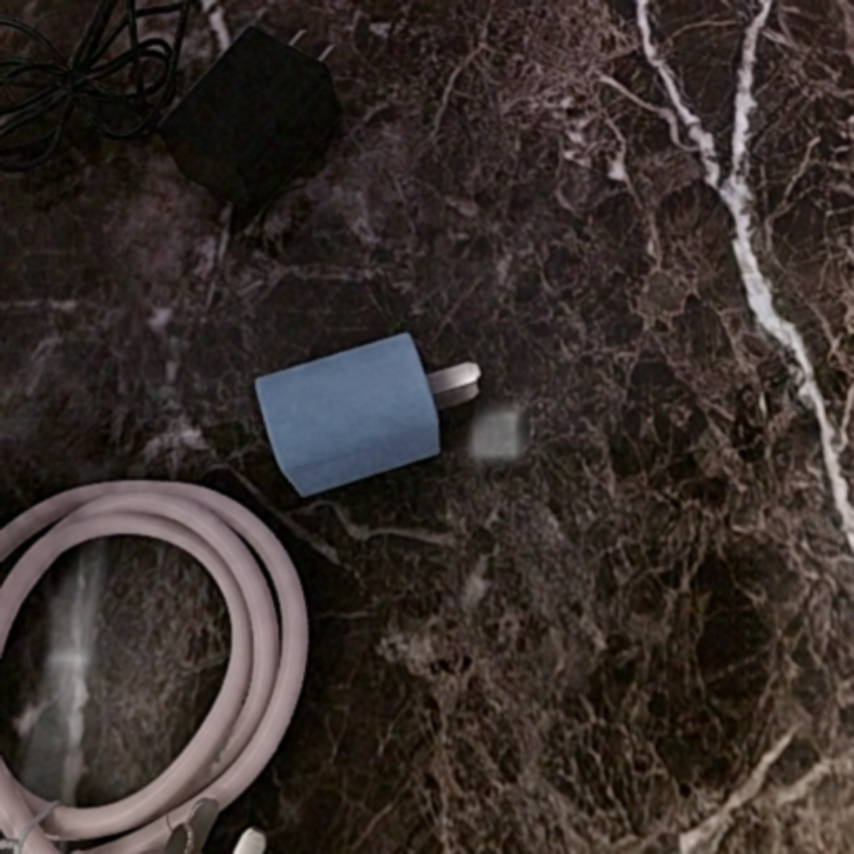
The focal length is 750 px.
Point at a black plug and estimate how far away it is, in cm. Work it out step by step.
Location: (227, 124)
Edge pixels: (194, 181), (302, 51)
Size in pixels = sqrt((302 - 194)^2 + (181 - 51)^2) = 169 px
Physical size: about 5.6 cm
Distance from the camera = focal length * physical size / size in pixels = 750 * 5.6 / 169 = 24.9 cm
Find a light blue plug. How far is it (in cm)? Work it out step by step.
Location: (336, 404)
Edge pixels: (270, 440), (480, 376)
Size in pixels = sqrt((480 - 270)^2 + (440 - 376)^2) = 220 px
Physical size: about 5.9 cm
Distance from the camera = focal length * physical size / size in pixels = 750 * 5.9 / 220 = 20.1 cm
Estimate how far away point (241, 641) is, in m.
0.200
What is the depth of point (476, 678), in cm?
20.8
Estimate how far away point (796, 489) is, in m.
0.223
